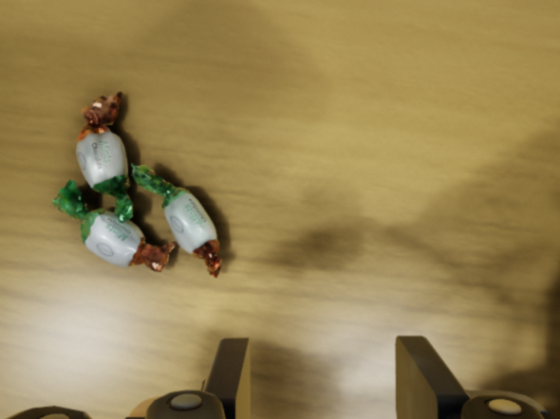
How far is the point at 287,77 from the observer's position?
9.68 inches

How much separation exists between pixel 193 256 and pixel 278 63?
0.096 metres

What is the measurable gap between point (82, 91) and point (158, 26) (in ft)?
0.150

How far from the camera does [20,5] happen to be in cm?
24.5

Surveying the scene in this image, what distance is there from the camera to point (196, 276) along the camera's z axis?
0.239 meters

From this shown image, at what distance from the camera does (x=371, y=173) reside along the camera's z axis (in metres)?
0.244

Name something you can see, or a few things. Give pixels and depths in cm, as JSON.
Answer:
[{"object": "wrapped sweet", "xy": [95, 158], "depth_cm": 22.3}]

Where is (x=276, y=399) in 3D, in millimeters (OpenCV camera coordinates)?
(-1, 84, 236)

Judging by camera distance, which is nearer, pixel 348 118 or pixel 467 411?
pixel 467 411

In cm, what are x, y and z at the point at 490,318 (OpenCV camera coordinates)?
(9.5, 4.9, 24.1)

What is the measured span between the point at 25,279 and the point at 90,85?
0.297 ft

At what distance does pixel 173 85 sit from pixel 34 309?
0.116 metres

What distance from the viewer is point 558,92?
0.815 ft

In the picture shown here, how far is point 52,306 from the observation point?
23.6 cm

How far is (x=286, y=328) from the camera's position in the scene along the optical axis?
238 mm

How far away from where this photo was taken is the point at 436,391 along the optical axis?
0.307 ft

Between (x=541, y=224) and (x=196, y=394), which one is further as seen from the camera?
(x=541, y=224)
